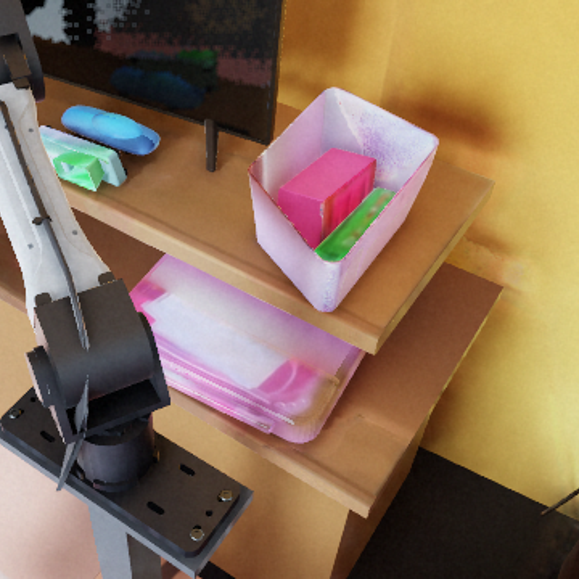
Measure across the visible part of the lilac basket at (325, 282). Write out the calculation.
Physical size ≈ 20.3 cm
Edge pixels: (274, 260), (390, 112)
Apparent size = √((390 − 274)² + (260 − 112)²) = 188 px
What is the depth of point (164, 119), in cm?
100.2
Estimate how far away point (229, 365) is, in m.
0.855
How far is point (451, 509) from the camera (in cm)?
135.4
